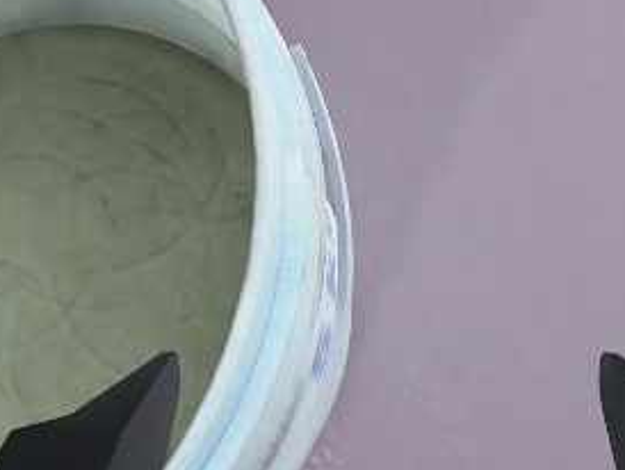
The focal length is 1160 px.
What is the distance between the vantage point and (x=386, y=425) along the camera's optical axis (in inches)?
15.05

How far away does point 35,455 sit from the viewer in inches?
4.87

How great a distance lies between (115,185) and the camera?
0.376 metres

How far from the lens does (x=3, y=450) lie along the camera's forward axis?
0.410 ft

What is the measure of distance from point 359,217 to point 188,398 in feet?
0.288

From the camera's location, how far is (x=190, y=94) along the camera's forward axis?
0.371 meters

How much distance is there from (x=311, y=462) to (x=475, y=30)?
0.159 metres

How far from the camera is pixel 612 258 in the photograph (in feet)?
1.242

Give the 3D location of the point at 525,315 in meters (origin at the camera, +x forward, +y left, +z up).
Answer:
(0.380, -0.071, -0.027)

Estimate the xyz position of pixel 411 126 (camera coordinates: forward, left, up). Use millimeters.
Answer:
(400, -35, 38)

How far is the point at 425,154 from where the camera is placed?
398 millimetres

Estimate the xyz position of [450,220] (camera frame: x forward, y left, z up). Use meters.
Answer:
(0.391, -0.047, 0.005)

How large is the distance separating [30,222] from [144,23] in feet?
0.246

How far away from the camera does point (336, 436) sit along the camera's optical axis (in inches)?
15.14

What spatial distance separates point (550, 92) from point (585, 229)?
49 mm

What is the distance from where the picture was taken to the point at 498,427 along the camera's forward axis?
375 millimetres
